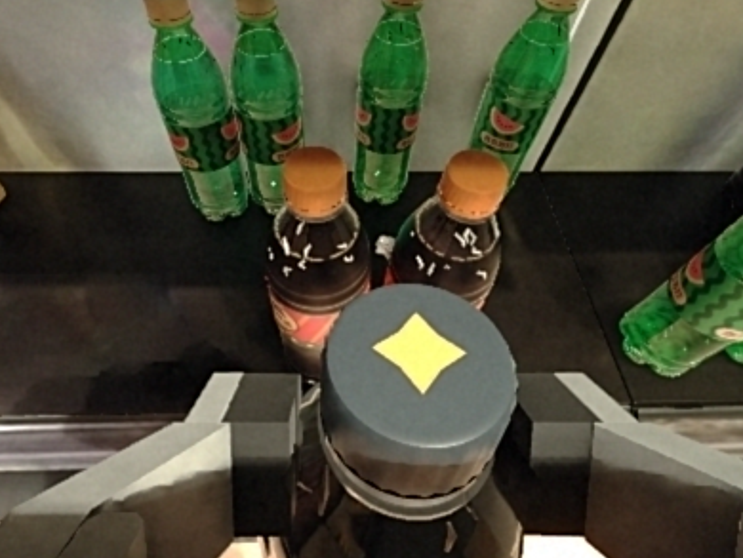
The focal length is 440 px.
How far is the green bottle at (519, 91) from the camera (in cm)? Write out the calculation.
Physical size ≈ 6.0 cm
Opposite edges: (489, 77), (550, 106)
Size in the image = √((550 − 489)² + (106 − 77)²) = 68 px
Distance = focal length × physical size / size in the image = 440 × 6.0 / 68 = 38.8 cm
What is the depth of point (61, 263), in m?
0.45
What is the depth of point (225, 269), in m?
0.45
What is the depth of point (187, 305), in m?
0.42
